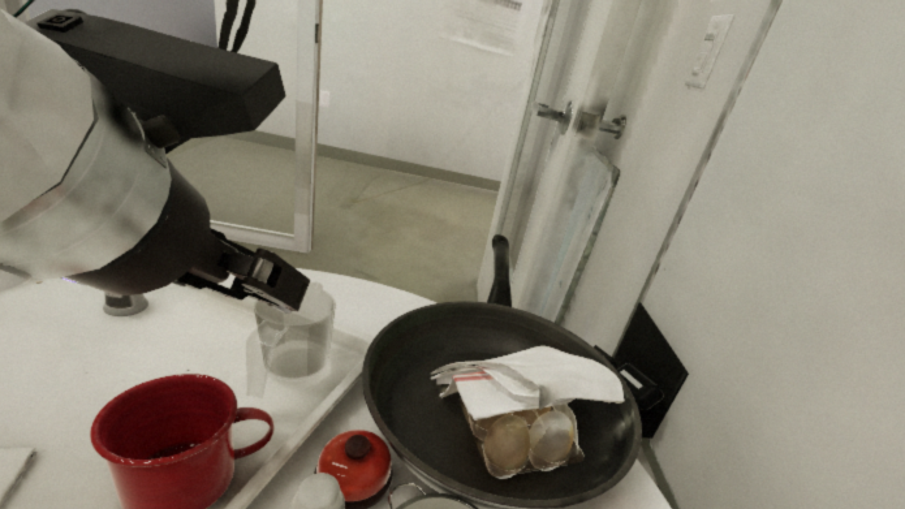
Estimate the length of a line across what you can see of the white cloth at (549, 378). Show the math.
Actual size ≈ 18.6 cm
Edges: (446, 390), (611, 371)
Apparent size = √((611 - 446)² + (390 - 371)²) = 166 px
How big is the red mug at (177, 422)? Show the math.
Actual size ≈ 11.0 cm
Edges: (157, 378), (214, 501)
Apparent size = √((214 - 157)² + (501 - 378)²) = 136 px
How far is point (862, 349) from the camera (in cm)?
42.8
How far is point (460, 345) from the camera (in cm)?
61.7
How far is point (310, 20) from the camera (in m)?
1.727
